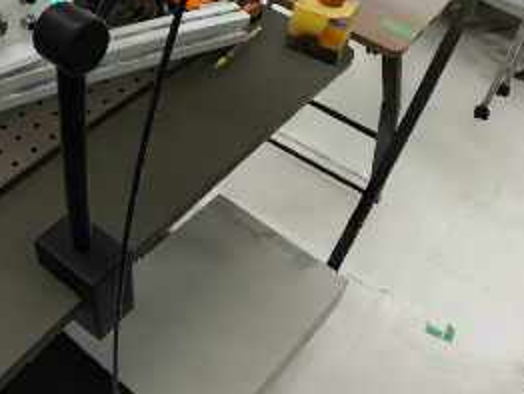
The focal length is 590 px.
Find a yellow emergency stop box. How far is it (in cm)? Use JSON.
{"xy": [313, 15], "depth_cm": 72.1}
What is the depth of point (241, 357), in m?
1.006
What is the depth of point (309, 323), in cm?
108.7
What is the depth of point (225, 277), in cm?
111.9
